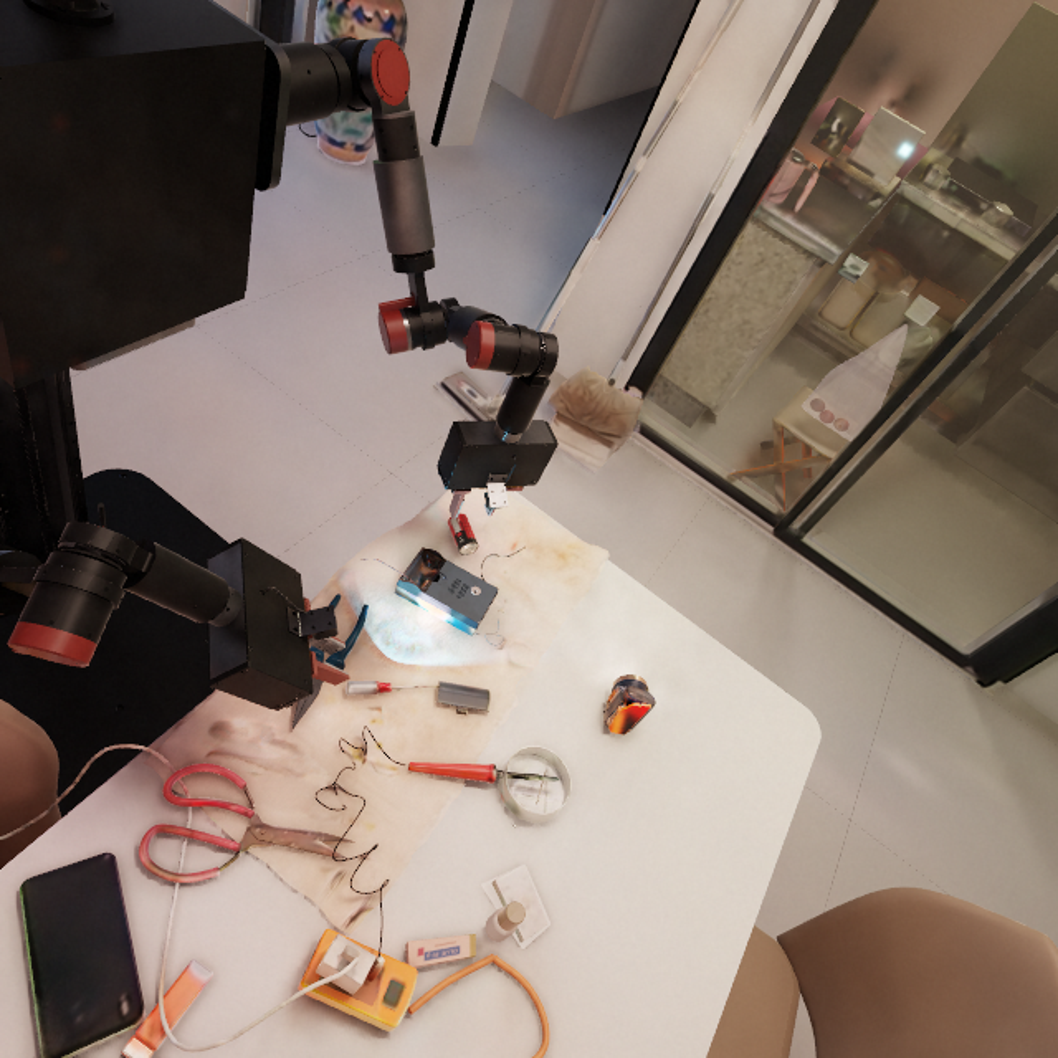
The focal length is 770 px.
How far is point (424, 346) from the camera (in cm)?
111.4
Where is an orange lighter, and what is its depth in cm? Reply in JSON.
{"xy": [200, 972], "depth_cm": 72.2}
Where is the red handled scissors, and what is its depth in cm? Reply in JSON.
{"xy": [318, 843], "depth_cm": 82.9}
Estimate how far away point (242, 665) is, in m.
0.655
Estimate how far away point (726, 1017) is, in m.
1.180
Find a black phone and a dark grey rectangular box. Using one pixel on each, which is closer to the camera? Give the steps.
Black phone: pixel (68, 992), depth: about 68.2 cm
Dark grey rectangular box: pixel (470, 592), depth: about 107.7 cm
Compare the depths: 68.2 < 107.7
Closer: black phone
